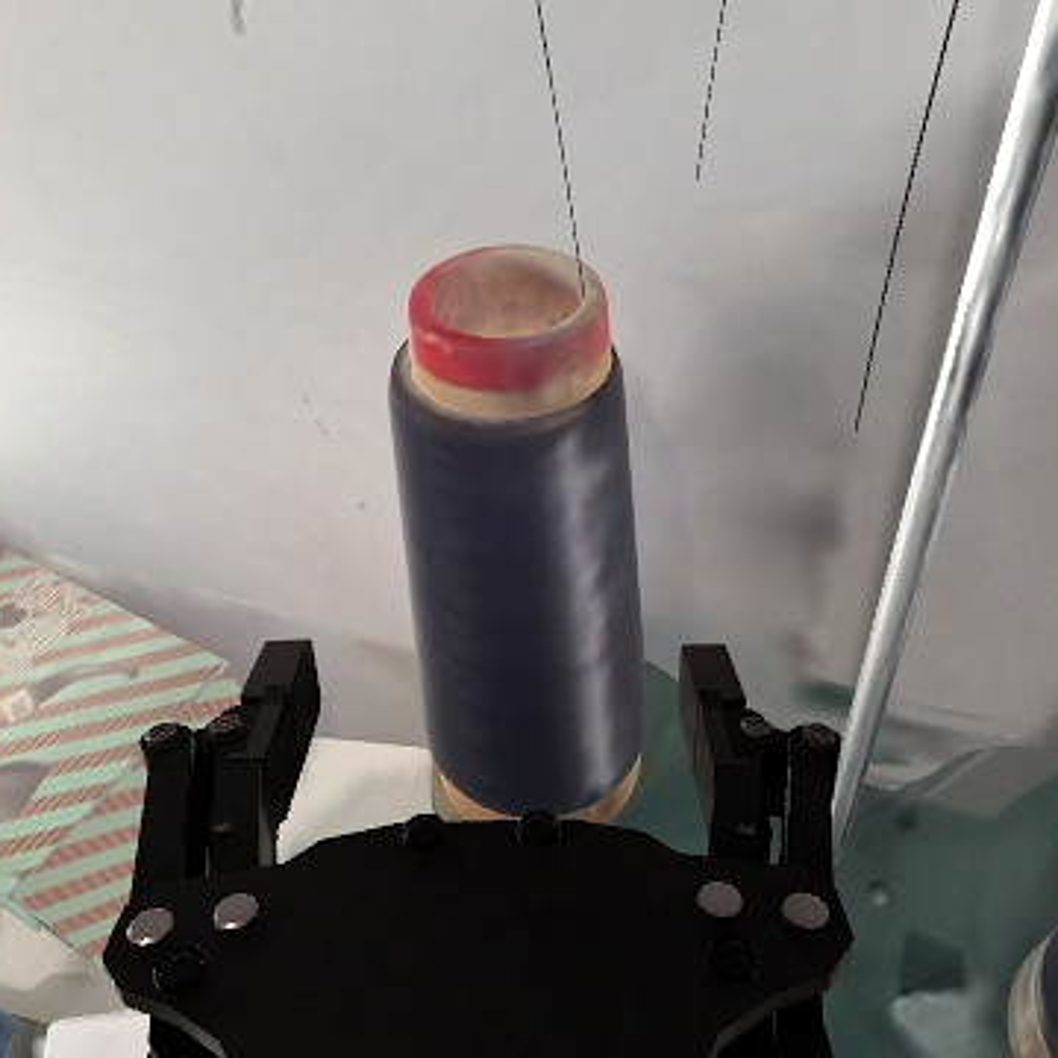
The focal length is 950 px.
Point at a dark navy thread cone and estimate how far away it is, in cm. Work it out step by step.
Position in the image: (489, 586)
Opposite edges: (403, 545), (634, 527)
Size in the image = sqrt((634 - 403)^2 + (545 - 527)^2) = 232 px
True size: about 5.4 cm
Distance = focal length * true size / size in the image = 950 * 5.4 / 232 = 22.1 cm
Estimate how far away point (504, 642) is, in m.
0.219
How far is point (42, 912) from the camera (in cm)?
31.3
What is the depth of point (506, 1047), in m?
0.101
